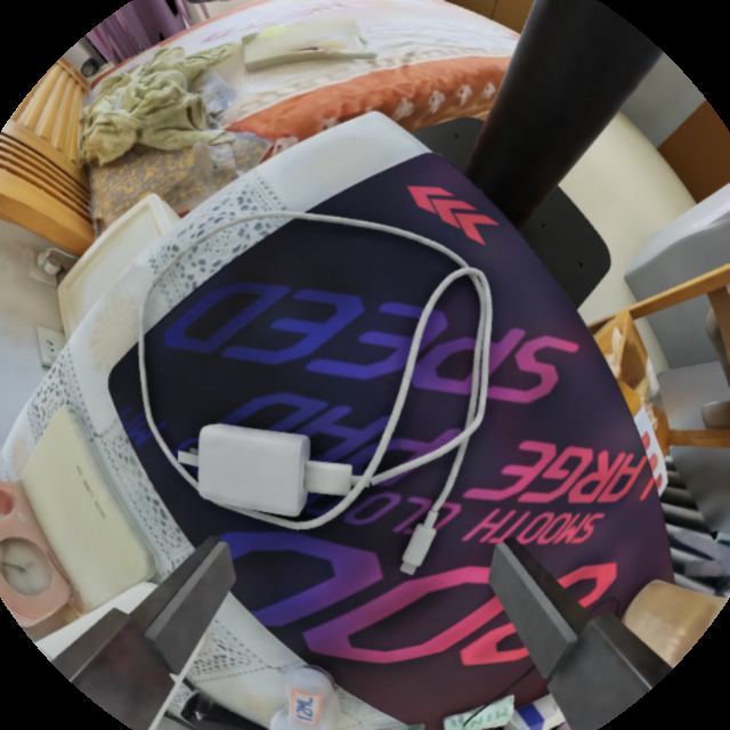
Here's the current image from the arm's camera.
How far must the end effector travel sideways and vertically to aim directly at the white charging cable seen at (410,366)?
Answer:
To line the gripper up with the white charging cable seen at (410,366), it should move 2.3 centimetres to the right and 6.7 centimetres up.
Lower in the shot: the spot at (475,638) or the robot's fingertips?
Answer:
In the shot, the spot at (475,638) appears lower than the robot's fingertips.
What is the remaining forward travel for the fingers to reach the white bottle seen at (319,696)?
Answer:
Counting only the direction the gripper points, the white bottle seen at (319,696) is ahead of the jaw tips by 2.2 centimetres.
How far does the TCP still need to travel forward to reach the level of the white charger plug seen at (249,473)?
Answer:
The forward distance from the fingertips along the tool axis to the white charger plug seen at (249,473) is 4.5 centimetres.
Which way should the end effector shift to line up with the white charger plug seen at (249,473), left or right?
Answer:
To bring the tool in line with the white charger plug seen at (249,473), nudge it left.
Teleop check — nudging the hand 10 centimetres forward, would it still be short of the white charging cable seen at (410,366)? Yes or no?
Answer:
No
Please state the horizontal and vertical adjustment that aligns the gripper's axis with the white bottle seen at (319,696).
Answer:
To center the white bottle seen at (319,696) on the tool axis, the gripper moves 2.8 centimetres to the left and 14.5 centimetres down.
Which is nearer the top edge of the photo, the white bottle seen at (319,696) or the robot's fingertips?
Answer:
The robot's fingertips are closer to the top edge than the white bottle seen at (319,696).
